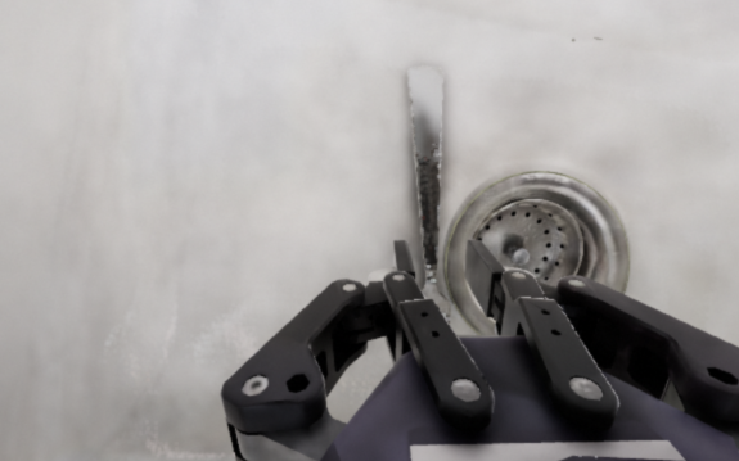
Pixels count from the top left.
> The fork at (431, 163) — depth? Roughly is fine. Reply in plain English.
As far as I can tell, the fork at (431, 163) is 18 cm from the camera.
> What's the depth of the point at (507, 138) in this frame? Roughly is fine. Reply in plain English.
The estimated depth of the point at (507, 138) from the camera is 19 cm.
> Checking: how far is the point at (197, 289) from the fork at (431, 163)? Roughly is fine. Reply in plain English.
The 3D distance between the point at (197, 289) and the fork at (431, 163) comes to 15 cm.
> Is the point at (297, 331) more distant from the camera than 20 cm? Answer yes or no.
No.
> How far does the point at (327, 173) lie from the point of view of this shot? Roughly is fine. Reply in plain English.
In camera coordinates, the point at (327, 173) has a depth of 19 cm.
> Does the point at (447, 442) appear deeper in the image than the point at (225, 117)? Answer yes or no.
No.
